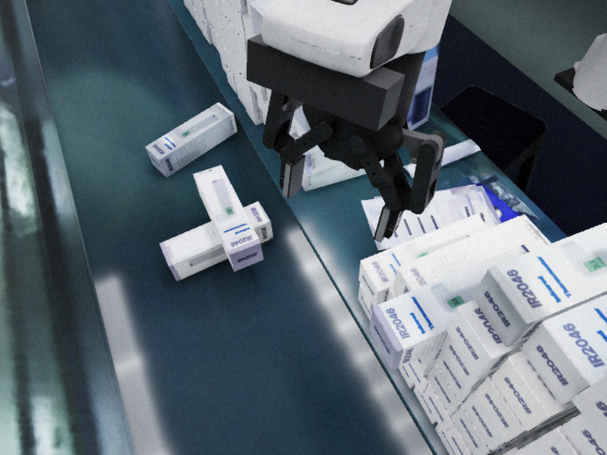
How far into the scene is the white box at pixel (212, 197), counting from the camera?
71.6 cm
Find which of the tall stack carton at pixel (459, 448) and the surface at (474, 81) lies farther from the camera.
the surface at (474, 81)
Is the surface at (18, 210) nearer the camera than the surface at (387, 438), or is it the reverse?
the surface at (387, 438)
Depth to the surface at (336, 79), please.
25.5 cm
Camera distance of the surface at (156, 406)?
63.4 cm
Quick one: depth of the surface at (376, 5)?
24.4 cm
